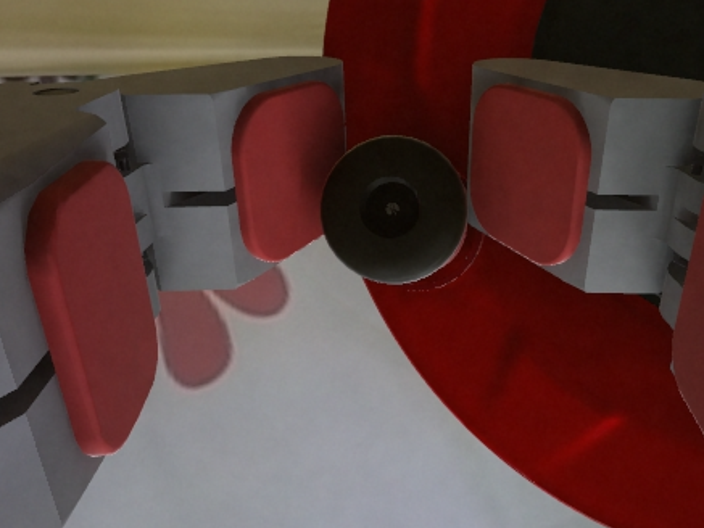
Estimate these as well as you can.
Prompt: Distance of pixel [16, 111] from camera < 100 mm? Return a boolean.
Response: True

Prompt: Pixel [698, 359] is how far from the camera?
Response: 70 mm

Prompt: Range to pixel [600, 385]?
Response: 144 mm

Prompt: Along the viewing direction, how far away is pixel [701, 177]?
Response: 86 mm

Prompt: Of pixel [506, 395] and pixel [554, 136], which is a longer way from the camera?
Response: Pixel [506, 395]

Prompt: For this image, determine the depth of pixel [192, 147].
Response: 98 mm

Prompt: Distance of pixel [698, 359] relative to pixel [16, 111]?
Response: 88 mm

